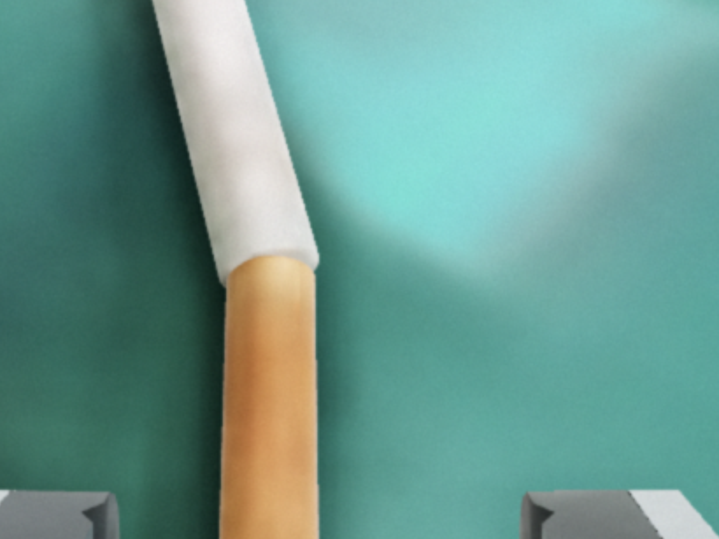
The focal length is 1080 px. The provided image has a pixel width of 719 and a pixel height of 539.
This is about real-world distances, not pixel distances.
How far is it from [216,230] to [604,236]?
0.057 metres

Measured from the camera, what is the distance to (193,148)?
152 millimetres

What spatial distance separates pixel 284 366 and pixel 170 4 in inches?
2.39

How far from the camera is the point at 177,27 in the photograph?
0.519ft

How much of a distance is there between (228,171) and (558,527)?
0.234 feet

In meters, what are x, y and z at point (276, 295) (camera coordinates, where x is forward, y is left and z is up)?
(0.139, 0.011, -0.003)

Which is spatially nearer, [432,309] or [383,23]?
[432,309]

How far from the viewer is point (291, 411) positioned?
13.3cm

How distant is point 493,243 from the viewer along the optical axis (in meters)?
0.159

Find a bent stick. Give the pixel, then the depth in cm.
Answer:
(265, 367), 13.4 cm

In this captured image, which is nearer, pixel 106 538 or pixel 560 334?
pixel 106 538

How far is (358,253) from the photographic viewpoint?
157 mm

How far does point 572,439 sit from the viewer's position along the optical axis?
0.146 meters

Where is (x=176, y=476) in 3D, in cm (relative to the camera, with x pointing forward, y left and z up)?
(14.1, 2.4, -2.7)

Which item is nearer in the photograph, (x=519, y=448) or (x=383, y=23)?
(x=519, y=448)

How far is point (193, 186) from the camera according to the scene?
0.161 metres

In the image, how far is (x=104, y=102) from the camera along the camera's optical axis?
167 mm
